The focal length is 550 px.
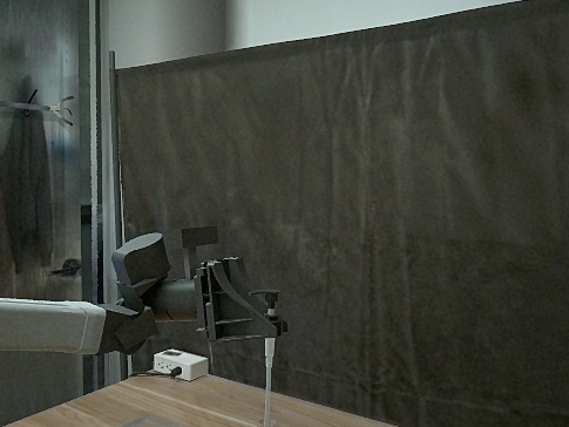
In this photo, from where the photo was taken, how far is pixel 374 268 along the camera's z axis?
121.5 centimetres

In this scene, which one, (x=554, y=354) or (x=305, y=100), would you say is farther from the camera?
(x=305, y=100)

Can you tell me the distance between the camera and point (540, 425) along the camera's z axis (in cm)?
105.6

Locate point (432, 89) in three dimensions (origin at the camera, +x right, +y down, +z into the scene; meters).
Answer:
(0.309, -0.258, 1.133)

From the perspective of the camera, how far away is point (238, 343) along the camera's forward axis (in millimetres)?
1431

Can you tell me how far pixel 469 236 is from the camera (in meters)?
1.106

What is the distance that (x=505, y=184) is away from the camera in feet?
3.527

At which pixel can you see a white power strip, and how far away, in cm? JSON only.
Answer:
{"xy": [173, 361], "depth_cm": 147.7}

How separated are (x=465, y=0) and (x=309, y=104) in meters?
0.810

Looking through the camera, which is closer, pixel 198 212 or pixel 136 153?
pixel 198 212

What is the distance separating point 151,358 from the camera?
5.328 ft

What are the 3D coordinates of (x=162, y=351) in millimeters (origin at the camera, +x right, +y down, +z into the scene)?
(-353, 398, 1611)

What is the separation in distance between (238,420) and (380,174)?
0.625 metres

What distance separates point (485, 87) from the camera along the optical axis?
1.075 m

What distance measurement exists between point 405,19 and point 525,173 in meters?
0.989

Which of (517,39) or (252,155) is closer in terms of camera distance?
(517,39)

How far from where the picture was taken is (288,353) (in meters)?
1.348

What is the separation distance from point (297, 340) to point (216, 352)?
0.261 m
